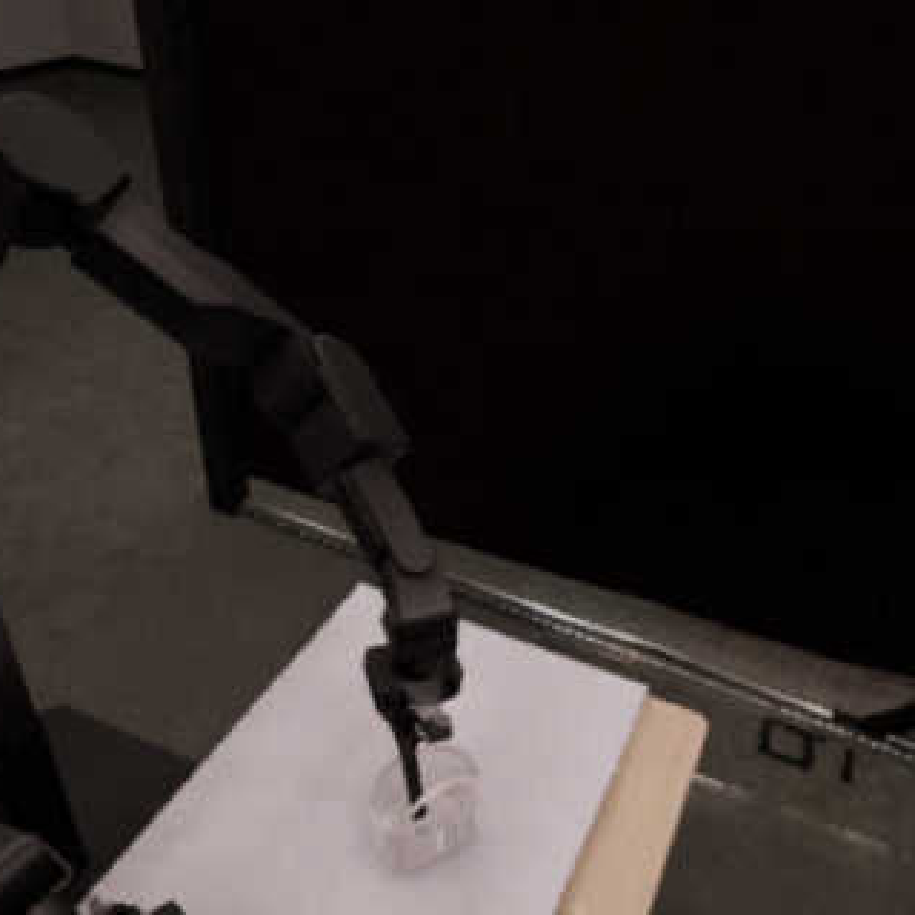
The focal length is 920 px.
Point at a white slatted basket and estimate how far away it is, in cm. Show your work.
Pixel: (396, 822)
Edges: (372, 828), (480, 774)
Span in the image = √((480 − 372)² + (828 − 774)²) = 121 px
True span ≈ 14.4 cm
Depth = focal length × true span / span in the image = 920 × 14.4 / 121 = 109.5 cm
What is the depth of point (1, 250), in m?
0.892
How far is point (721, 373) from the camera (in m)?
1.960
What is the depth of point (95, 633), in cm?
222.7
